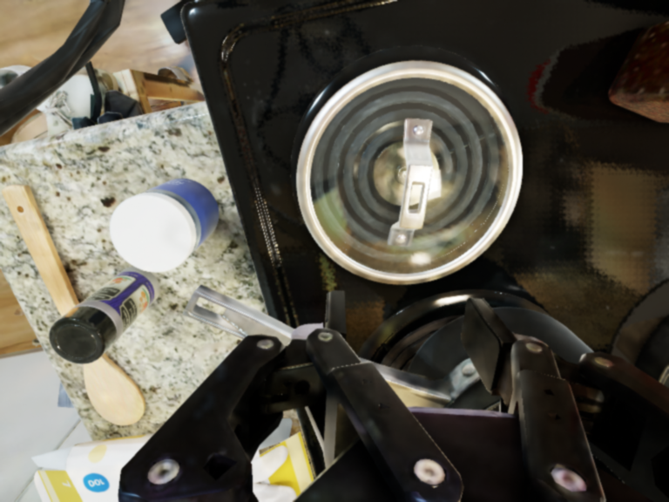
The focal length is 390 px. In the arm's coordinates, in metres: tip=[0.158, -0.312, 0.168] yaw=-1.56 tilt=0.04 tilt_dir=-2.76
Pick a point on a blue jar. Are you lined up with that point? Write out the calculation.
Blue jar: pixel (196, 198)
Going straight down, the gripper lands at: (370, 223)
Offset right in the image ≈ -0.152 m
Offset up in the image ≈ 0.005 m
Image right, in the arm's axes = (cos(yaw), sin(yaw)) = (cos(-1.56), sin(-1.56)) = (0.011, -1.000)
Image up, in the arm's axes = (-sin(yaw), cos(yaw)) = (1.000, 0.011)
Move = offset right · image right + offset up · image up = -0.152 · (0.011, -1.000) + 0.005 · (1.000, 0.011) = (0.003, 0.152) m
Goal = tip + move = (0.158, -0.312) + (0.003, 0.152) = (0.161, -0.160) m
Length of the move = √(0.003² + 0.152²) = 0.152 m
Lined up (within 0.02 m)? 0.152 ≥ 0.02, so no
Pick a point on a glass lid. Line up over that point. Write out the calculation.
Glass lid: pixel (383, 156)
Going straight down, the gripper lands at: (370, 223)
Offset right in the image ≈ 0.006 m
Offset up in the image ≈ 0.053 m
Image right, in the arm's axes = (cos(yaw), sin(yaw)) = (cos(-1.56), sin(-1.56)) = (0.011, -1.000)
Image up, in the arm's axes = (-sin(yaw), cos(yaw)) = (1.000, 0.011)
Move = offset right · image right + offset up · image up = 0.006 · (0.011, -1.000) + 0.053 · (1.000, 0.011) = (0.053, -0.005) m
Goal = tip + move = (0.158, -0.312) + (0.053, -0.005) = (0.211, -0.317) m
Length of the move = √(0.053² + (-0.005)²) = 0.053 m
Lined up before moving (within 0.02 m)? 0.053 ≥ 0.02, so no
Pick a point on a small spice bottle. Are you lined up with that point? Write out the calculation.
Small spice bottle: pixel (138, 283)
Going straight down, the gripper lands at: (370, 223)
Offset right in the image ≈ -0.218 m
Offset up in the image ≈ -0.087 m
Image right, in the arm's axes = (cos(yaw), sin(yaw)) = (cos(-1.56), sin(-1.56)) = (0.011, -1.000)
Image up, in the arm's axes = (-sin(yaw), cos(yaw)) = (1.000, 0.011)
Move = offset right · image right + offset up · image up = -0.218 · (0.011, -1.000) + (-0.087) · (1.000, 0.011) = (-0.089, 0.217) m
Goal = tip + move = (0.158, -0.312) + (-0.089, 0.217) = (0.069, -0.095) m
Length of the move = √((-0.089)² + 0.217²) = 0.235 m
Lined up (within 0.02 m)? 0.235 ≥ 0.02, so no
